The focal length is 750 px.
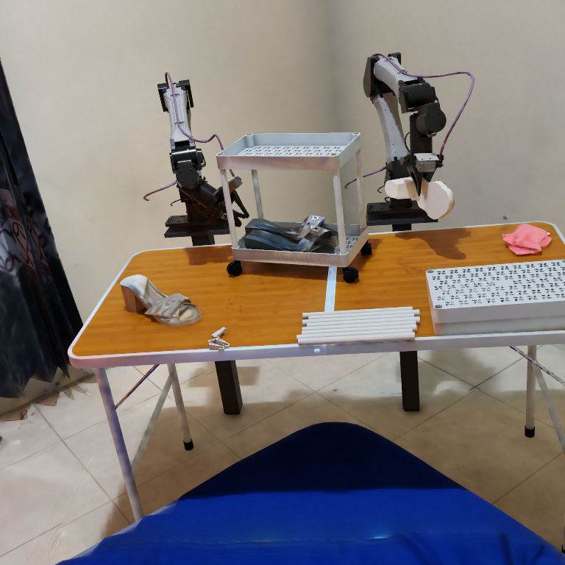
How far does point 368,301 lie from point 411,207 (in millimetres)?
507

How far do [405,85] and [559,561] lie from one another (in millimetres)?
1166

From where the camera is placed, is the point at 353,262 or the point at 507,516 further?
the point at 353,262

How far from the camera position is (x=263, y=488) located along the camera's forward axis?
1.853 m

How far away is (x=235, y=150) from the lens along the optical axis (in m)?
1.955

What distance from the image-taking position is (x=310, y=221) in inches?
78.38

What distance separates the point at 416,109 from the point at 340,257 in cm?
41.9

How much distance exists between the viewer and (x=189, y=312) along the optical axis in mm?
1811

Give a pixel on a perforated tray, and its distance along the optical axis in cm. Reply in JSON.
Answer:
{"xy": [297, 140], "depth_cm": 196.1}

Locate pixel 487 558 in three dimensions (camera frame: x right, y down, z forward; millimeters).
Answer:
(429, 578, 1568)

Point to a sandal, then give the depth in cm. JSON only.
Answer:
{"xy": [438, 205], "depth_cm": 185.4}

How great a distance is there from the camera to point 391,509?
5.675ft

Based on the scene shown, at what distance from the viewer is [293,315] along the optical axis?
1.755 metres

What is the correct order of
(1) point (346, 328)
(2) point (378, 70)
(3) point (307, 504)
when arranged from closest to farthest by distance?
(1) point (346, 328), (3) point (307, 504), (2) point (378, 70)

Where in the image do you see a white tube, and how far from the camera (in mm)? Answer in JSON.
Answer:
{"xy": [321, 320], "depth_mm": 1687}

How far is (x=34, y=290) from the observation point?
2.671 meters

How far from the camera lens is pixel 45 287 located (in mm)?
2680

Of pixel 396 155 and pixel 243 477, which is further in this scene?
pixel 396 155

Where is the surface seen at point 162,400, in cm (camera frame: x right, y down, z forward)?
(-35.5, 34.8, 221.0)

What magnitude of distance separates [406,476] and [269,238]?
69.0 cm
